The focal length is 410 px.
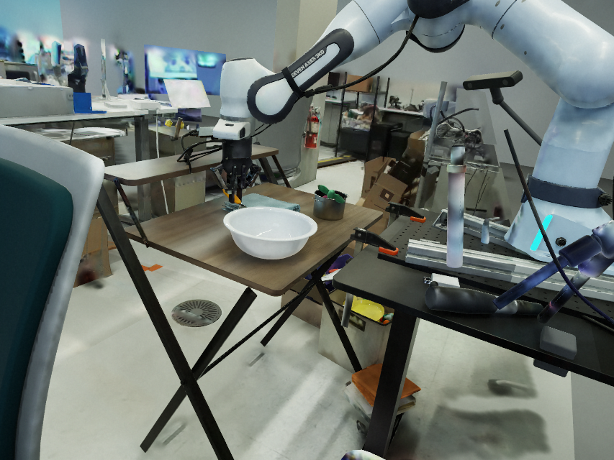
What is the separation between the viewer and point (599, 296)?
794mm

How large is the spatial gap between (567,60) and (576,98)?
0.210ft

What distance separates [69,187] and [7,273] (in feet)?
0.345

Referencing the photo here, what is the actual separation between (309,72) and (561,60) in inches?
17.77

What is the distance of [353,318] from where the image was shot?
154.3 centimetres

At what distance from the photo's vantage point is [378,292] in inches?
29.72

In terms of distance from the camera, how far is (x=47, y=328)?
1.237 ft

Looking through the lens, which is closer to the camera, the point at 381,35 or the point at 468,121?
the point at 381,35

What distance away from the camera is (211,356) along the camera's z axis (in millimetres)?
919

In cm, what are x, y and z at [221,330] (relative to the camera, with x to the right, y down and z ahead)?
(-18.6, 21.9, 88.0)

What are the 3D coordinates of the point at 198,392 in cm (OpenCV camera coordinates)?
(-25.8, 38.7, 96.2)

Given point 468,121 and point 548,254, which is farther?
point 468,121

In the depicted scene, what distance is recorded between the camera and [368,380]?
1.446 meters

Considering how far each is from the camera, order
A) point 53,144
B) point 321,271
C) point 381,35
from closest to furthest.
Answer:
1. point 53,144
2. point 381,35
3. point 321,271

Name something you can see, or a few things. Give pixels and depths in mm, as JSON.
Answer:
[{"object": "white bowl", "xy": [278, 239], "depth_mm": 825}, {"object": "black tapered cylinder", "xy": [443, 301], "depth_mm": 686}]

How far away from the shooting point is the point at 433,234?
1035 millimetres

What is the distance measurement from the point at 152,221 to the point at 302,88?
498 millimetres

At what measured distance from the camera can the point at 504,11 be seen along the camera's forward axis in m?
0.781
